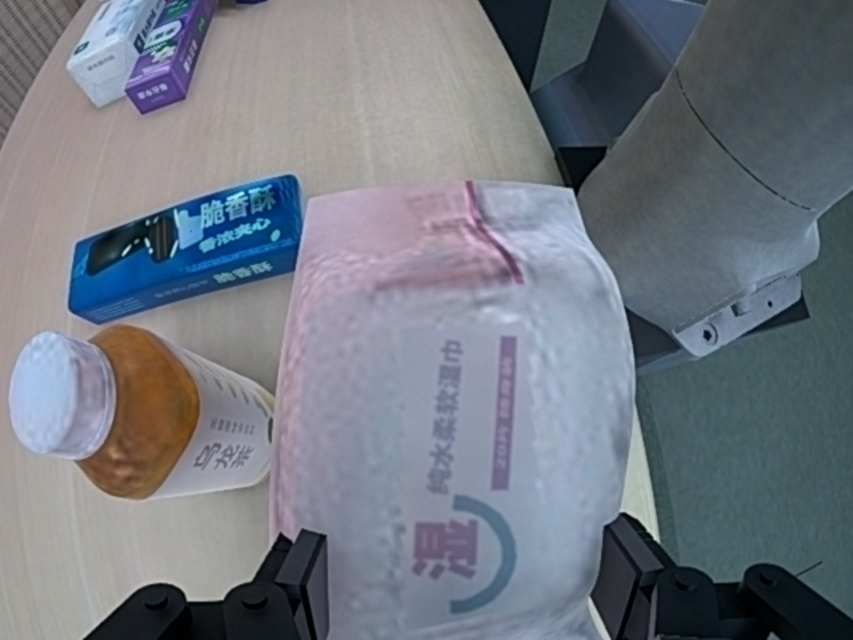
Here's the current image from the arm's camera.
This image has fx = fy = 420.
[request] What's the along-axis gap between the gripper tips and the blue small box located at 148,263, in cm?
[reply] Approx. 14.8 cm.
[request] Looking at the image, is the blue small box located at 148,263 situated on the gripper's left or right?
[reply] It's left for the blue small box located at 148,263.
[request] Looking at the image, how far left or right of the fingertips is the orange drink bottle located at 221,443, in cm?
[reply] 9.5 cm to the left or so.
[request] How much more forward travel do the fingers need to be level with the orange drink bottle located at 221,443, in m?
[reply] 0.052 m.
